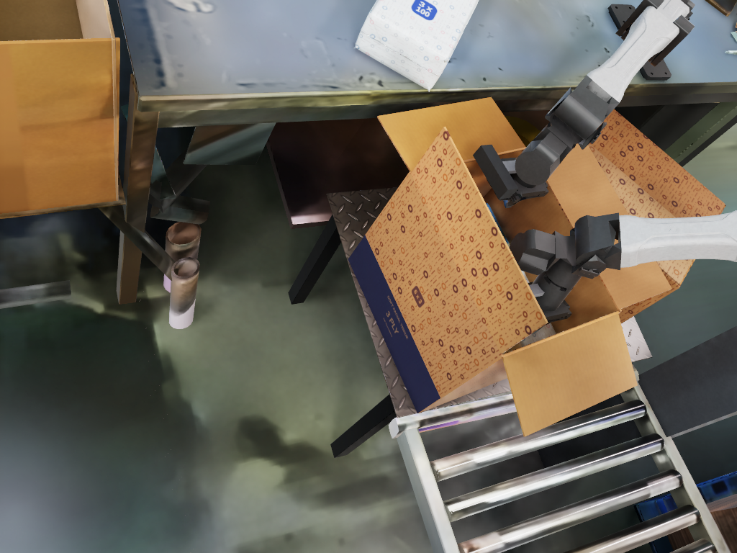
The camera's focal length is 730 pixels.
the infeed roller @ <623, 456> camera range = 1.47m
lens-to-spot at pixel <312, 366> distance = 1.84m
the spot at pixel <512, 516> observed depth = 1.84m
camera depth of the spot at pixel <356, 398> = 1.84m
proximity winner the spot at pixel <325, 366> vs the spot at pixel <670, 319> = the spot at pixel <325, 366>
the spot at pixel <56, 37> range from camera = 1.42m
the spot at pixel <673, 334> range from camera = 2.30m
